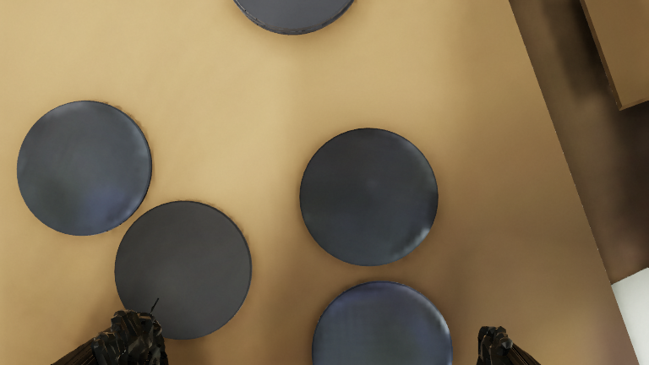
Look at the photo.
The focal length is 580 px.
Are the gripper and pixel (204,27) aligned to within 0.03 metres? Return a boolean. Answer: False
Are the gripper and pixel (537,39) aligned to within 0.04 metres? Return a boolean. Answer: False
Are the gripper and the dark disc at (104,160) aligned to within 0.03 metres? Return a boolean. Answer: False
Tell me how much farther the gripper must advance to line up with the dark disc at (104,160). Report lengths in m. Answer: 0.080 metres.
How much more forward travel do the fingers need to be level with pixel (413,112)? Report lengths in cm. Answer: About 9.1 centimetres, forward only.
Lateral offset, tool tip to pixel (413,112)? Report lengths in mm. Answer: 24 millimetres right to line up with pixel (413,112).
